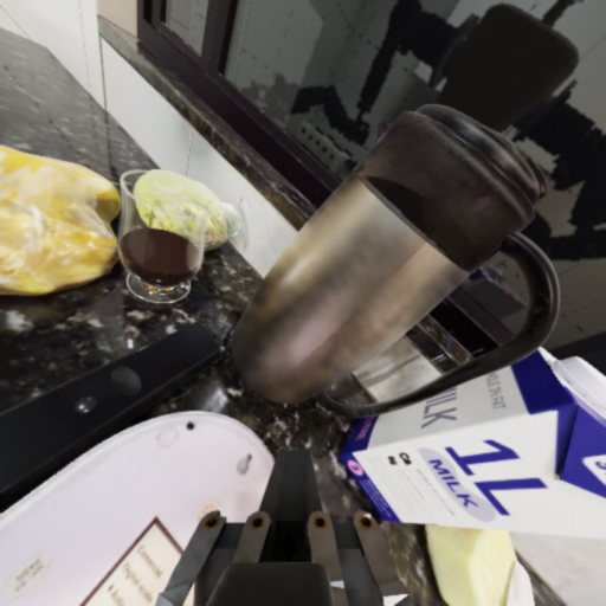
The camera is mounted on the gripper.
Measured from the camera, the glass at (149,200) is 7.4 inches away.
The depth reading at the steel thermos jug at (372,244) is 4.2 inches.
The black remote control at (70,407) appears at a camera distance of 5.0 inches.
